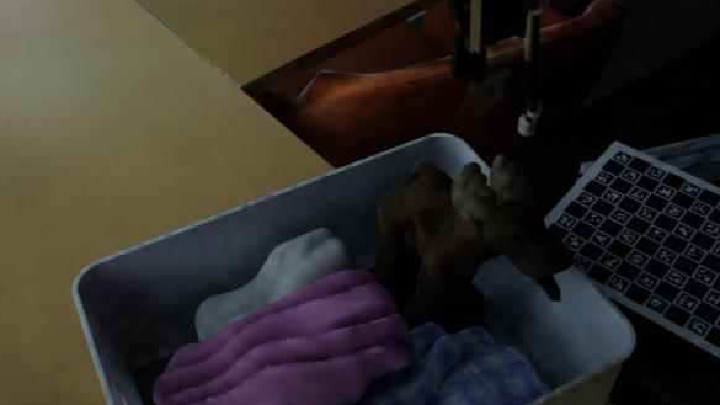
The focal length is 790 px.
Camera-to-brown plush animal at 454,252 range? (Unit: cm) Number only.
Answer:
67.7
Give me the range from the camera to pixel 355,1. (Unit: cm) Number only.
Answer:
123.1
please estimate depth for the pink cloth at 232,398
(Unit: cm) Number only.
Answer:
60.5
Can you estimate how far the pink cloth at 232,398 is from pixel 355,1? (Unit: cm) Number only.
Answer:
78.3
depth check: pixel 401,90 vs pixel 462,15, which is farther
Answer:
pixel 401,90
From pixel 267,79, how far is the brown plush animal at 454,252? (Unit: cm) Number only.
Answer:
53.5
